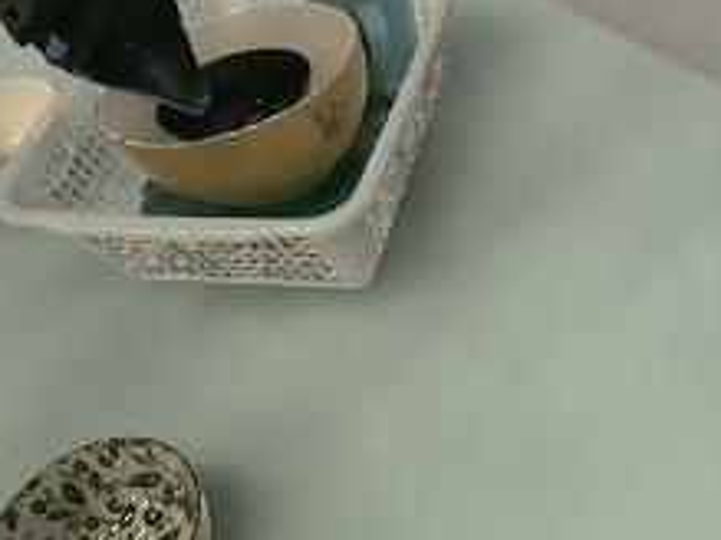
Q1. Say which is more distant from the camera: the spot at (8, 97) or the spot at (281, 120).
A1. The spot at (8, 97).

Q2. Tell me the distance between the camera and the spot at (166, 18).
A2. About 43.8 cm.

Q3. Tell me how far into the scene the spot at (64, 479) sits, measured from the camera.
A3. About 47.2 cm.

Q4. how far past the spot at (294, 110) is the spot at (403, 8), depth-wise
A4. About 12.6 cm.

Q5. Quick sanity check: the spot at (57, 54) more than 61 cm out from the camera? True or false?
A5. False.

